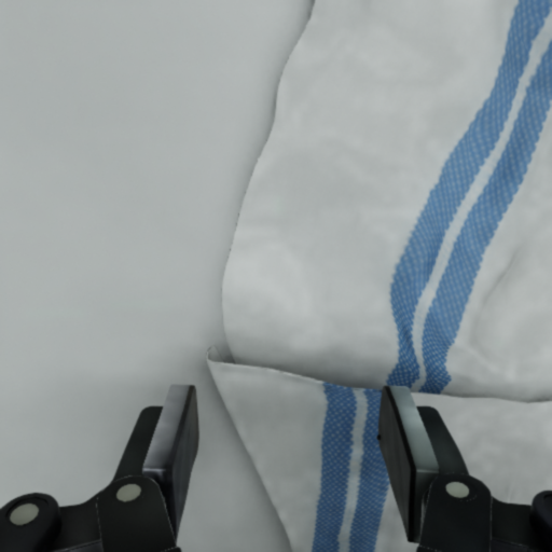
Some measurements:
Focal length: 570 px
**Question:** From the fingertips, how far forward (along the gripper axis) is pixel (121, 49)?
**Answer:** 0.047 m

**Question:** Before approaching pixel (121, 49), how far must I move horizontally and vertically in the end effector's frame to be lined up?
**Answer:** left: 0.051 m, then up: 0.095 m

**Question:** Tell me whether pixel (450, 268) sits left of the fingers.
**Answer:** no

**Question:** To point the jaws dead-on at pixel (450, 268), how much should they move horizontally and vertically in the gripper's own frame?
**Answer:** right: 0.052 m, then up: 0.029 m

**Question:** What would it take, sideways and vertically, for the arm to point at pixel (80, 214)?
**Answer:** left: 0.070 m, then up: 0.043 m

